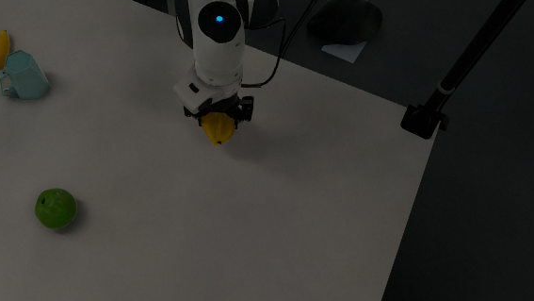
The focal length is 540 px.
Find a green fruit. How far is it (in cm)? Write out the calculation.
Pixel: (54, 201)
Opposite edges: (56, 188), (56, 229)
Size in pixels = 229 − 188 = 41 px
Physical size ≈ 8.4 cm
Depth = focal length × physical size ÷ size in pixels = 540 × 8.4 ÷ 41 = 110.6 cm
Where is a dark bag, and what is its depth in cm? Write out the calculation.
Pixel: (330, 22)
Opposite edges: (315, 12), (379, 28)
Size in pixels = √((379 − 315)² + (28 − 12)²) = 66 px
Physical size ≈ 28.1 cm
Depth = focal length × physical size ÷ size in pixels = 540 × 28.1 ÷ 66 = 229.9 cm
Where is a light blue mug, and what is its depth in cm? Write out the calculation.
Pixel: (28, 70)
Opposite edges: (6, 56), (31, 99)
Size in pixels = √((31 − 6)² + (99 − 56)²) = 50 px
Physical size ≈ 11.8 cm
Depth = focal length × physical size ÷ size in pixels = 540 × 11.8 ÷ 50 = 127.4 cm
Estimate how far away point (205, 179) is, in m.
1.205
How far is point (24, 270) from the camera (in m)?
1.103
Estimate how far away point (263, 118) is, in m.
1.281
